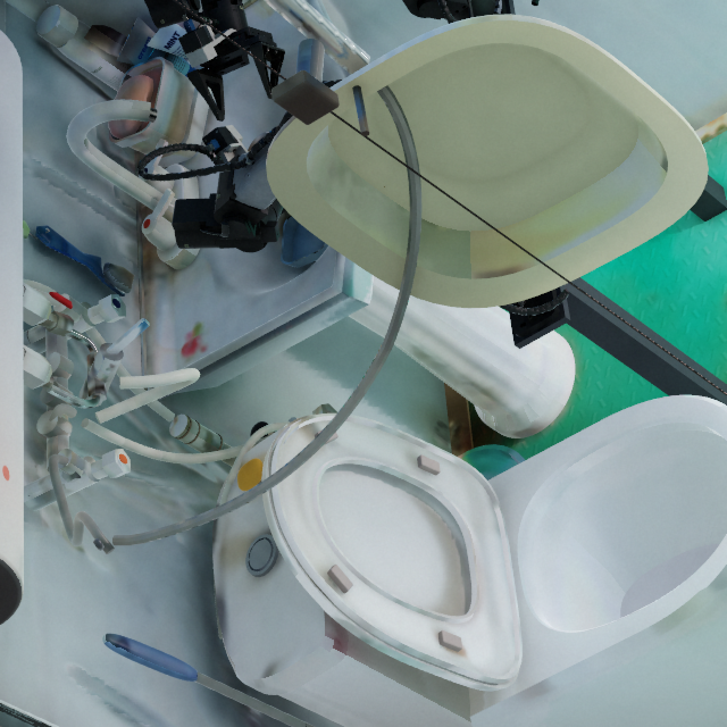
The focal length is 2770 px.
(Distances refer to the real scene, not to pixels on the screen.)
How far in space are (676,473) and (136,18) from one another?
1.053m

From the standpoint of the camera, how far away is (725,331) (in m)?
4.224

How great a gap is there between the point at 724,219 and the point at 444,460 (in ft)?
2.549

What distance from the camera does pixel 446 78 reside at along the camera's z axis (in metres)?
2.653

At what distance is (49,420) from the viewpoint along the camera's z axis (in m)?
3.539

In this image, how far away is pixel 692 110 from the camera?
439.3 cm

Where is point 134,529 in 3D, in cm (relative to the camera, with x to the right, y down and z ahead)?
(-30.7, 22.3, 370.9)

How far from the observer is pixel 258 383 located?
13.495 ft

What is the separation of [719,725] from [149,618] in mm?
829

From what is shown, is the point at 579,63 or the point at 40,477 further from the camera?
the point at 40,477

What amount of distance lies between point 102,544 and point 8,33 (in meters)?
1.158

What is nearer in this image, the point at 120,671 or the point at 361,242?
the point at 361,242

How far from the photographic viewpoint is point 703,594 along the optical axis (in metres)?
3.556

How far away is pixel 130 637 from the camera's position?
11.812 ft

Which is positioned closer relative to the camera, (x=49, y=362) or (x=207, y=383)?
(x=49, y=362)

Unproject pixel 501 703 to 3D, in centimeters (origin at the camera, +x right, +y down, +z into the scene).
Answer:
(18.5, 45.5, 369.7)

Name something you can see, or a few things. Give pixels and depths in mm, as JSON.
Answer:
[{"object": "white sink faucet spout", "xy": [88, 156], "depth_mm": 3853}, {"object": "valve knob", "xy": [107, 303], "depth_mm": 3635}, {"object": "grey-brown block", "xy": [319, 100], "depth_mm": 2465}, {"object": "blue handled brush", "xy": [165, 661], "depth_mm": 3492}]

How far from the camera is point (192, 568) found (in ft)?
12.393
